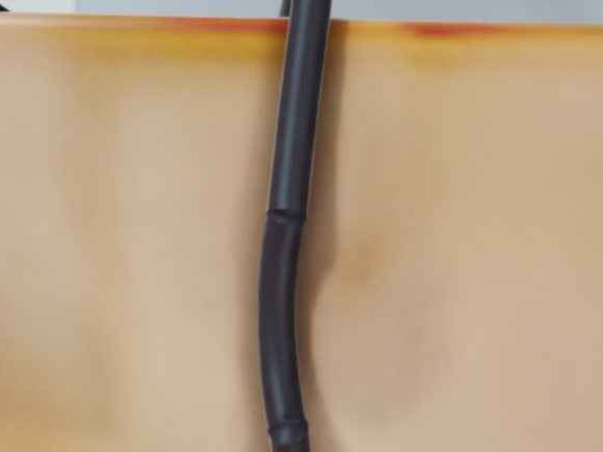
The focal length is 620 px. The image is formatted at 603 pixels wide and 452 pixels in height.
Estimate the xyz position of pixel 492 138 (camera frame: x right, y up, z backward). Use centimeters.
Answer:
(3.1, 1.4, -10.2)

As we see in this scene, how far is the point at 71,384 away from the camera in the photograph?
0.334 ft

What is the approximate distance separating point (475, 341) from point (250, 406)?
39mm

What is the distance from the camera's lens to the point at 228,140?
10.1 centimetres

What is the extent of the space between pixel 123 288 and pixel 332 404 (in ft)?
0.131

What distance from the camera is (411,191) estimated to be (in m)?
0.102

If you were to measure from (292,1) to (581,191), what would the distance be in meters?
0.056

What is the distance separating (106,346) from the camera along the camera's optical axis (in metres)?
0.102

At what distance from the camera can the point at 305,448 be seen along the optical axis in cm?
9.4

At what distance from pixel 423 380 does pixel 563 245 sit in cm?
3.2

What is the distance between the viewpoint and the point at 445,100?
102 mm

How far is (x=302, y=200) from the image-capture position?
93 millimetres

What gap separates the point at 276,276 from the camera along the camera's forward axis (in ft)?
0.311

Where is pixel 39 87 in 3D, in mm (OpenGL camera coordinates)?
(-43, 23, -99)
